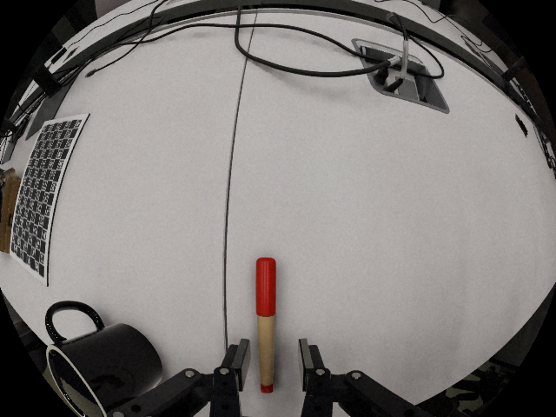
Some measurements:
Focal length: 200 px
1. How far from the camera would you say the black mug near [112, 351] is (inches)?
4
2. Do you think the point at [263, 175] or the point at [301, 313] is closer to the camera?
point at [301, 313]
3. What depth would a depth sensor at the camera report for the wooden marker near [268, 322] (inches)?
5
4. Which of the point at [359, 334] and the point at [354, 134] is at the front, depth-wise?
point at [359, 334]
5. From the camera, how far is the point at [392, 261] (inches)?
7
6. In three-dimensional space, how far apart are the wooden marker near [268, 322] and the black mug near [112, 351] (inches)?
6
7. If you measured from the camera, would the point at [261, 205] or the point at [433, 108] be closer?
point at [261, 205]
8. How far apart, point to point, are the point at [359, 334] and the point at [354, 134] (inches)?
8
